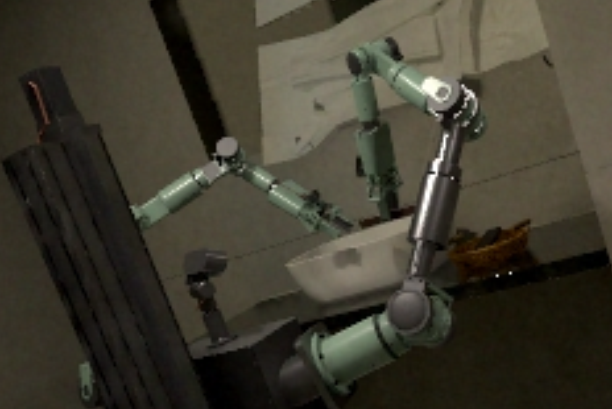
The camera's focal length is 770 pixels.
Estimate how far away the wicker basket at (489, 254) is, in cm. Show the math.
Actual size ~ 19.0 cm
Edges: (454, 262), (530, 233)
Apparent size = sqrt((530 - 454)**2 + (262 - 233)**2) = 81 px
Depth = focal length * actual size / apparent size = 770 * 19.0 / 81 = 180.6 cm
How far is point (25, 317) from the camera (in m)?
2.76
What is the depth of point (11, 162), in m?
1.24
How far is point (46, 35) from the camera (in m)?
2.60
